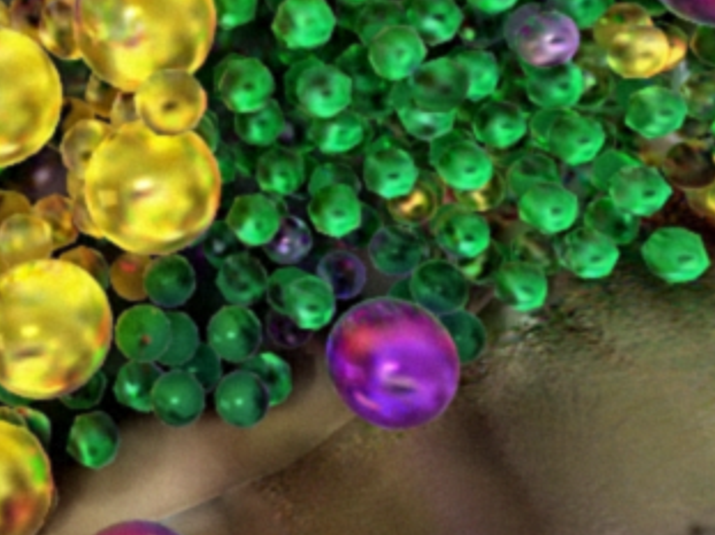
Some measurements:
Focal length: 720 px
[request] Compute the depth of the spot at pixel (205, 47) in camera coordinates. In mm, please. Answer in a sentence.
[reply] The spot at pixel (205, 47) appears at a camera distance of 137 millimeters.
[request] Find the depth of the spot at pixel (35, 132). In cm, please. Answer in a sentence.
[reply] The estimated depth of the spot at pixel (35, 132) from the camera is 13 centimeters.
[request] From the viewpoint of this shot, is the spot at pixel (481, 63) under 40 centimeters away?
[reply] yes
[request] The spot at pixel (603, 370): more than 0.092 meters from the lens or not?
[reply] yes
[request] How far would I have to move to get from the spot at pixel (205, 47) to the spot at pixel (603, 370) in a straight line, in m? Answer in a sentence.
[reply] Measured point to point, the spot at pixel (205, 47) and the spot at pixel (603, 370) are 0.13 meters apart.
